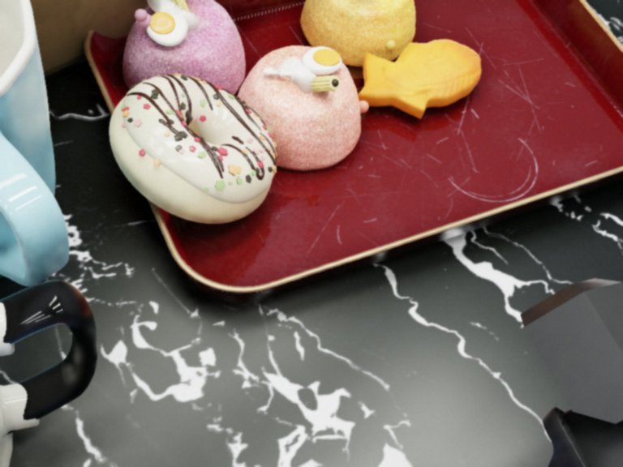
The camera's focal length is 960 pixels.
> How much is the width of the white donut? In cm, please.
The span of the white donut from edge to edge is 6.7 centimetres.
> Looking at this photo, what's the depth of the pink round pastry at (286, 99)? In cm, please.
The camera sees the pink round pastry at (286, 99) at a depth of 40.0 centimetres.
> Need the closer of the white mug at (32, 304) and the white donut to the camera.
Of the white mug at (32, 304) and the white donut, the one in front from the camera's view is the white mug.
